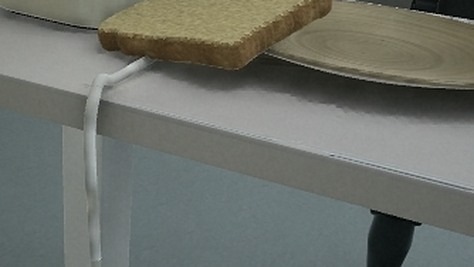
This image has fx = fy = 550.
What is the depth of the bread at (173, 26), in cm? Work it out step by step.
Physical span ≈ 15.8 cm
Opposite edges: (99, 26), (306, 26)
Span in pixels = 306 - 99 = 207 px
Depth = focal length · physical span / span in pixels = 550 · 15.8 / 207 = 42.0 cm
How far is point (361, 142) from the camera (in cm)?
31.5
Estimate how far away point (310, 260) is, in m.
1.486
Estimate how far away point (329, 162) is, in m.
0.294
